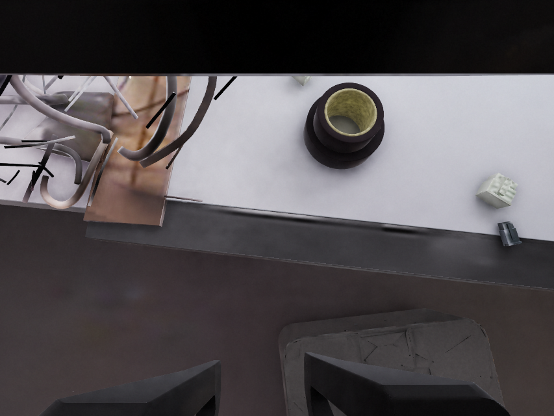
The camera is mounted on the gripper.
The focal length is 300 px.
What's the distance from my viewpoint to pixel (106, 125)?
Somewhere near 23.9 cm.
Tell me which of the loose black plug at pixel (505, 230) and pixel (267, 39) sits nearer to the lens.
That would be pixel (267, 39).
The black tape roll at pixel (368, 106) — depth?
The camera is 22.6 cm from the black tape roll at pixel (368, 106).
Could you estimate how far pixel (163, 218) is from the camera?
It's about 23.7 cm away.
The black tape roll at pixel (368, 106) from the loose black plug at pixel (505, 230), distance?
Somewhere around 14.3 cm.
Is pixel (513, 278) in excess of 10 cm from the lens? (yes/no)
Yes.
